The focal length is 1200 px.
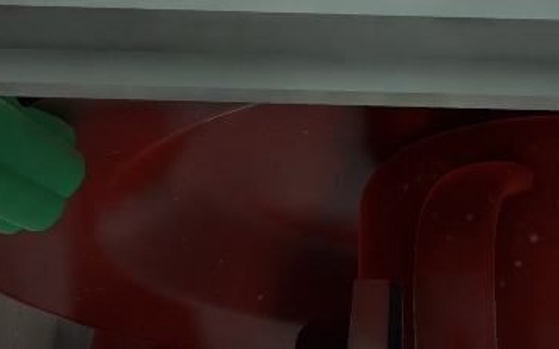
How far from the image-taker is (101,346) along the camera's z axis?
346 mm

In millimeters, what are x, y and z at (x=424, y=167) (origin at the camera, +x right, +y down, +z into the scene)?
(27, -1, 222)

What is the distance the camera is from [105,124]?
0.183 meters

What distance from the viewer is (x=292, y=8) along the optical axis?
11.0 cm

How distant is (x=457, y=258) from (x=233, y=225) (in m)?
0.120

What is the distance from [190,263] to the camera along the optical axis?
0.291m

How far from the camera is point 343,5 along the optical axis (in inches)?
4.31

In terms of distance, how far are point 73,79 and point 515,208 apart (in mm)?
111

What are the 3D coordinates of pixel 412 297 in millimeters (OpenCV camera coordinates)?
(24, 22, 217)

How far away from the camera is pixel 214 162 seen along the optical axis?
0.254 m

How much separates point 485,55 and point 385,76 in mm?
10

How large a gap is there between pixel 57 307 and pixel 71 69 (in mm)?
184

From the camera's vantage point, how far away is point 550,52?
0.115 meters

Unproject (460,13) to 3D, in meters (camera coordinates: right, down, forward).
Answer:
(0.017, -0.015, 0.109)

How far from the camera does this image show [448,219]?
18.2 centimetres

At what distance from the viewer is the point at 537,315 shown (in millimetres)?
202
